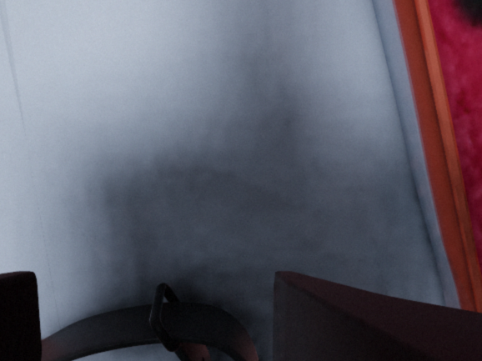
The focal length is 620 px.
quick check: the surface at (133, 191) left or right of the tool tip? left
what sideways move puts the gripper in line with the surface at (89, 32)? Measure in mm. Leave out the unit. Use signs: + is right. -23
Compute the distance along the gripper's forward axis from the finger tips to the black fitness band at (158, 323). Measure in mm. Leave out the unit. 50
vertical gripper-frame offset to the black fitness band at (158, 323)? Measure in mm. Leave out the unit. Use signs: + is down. 30
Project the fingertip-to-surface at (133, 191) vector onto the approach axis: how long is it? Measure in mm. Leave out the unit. 70
